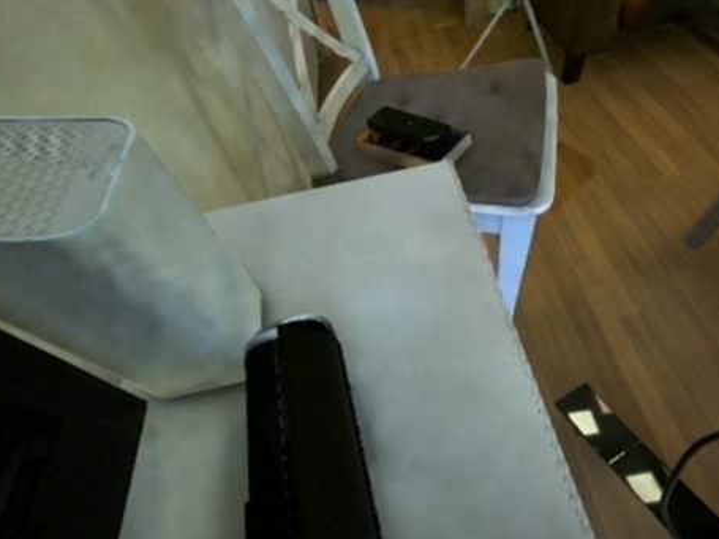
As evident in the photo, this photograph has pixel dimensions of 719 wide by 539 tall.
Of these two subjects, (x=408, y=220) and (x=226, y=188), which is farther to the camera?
(x=226, y=188)

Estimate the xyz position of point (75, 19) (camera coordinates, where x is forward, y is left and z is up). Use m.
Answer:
(0.426, 0.317, 0.276)

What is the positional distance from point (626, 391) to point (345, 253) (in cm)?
81.0

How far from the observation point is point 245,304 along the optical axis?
0.311 m

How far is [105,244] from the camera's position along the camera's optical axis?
6.96 inches

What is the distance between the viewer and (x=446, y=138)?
2.085 ft

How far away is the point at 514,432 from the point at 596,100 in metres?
1.652

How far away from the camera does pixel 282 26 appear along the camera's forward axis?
142.1cm

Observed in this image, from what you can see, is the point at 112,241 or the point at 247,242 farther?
the point at 247,242

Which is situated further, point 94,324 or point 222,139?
point 222,139

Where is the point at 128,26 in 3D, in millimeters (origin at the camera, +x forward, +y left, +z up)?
(517, 313, 328)

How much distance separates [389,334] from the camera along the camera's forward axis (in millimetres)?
311

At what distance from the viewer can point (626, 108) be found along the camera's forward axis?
1384mm

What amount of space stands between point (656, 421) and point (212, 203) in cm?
101.1

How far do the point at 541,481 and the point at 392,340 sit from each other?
0.470ft

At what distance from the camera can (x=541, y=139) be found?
65.3cm

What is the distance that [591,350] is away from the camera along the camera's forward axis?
87.1 cm
